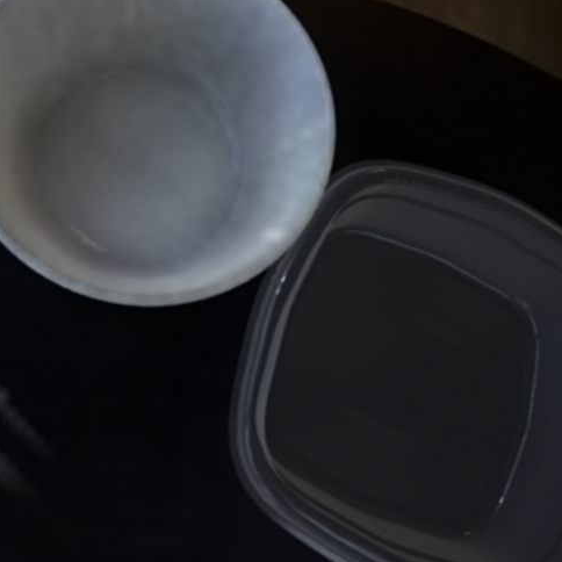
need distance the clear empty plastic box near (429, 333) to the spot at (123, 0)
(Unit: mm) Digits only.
226
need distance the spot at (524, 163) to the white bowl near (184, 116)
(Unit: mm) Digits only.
194
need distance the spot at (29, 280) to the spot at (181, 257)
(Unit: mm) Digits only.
75
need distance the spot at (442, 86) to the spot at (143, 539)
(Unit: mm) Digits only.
287
